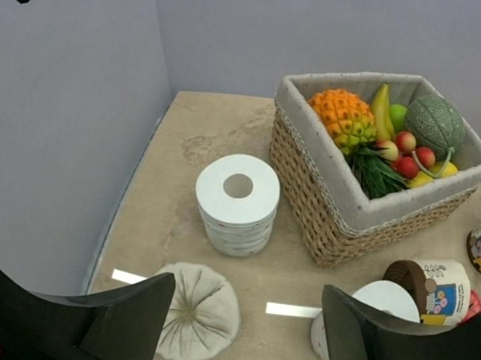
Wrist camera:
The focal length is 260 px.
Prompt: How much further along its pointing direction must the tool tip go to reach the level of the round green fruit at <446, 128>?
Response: 261 mm

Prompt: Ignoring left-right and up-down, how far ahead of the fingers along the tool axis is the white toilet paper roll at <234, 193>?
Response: 218 mm

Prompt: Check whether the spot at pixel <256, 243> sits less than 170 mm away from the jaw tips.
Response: No

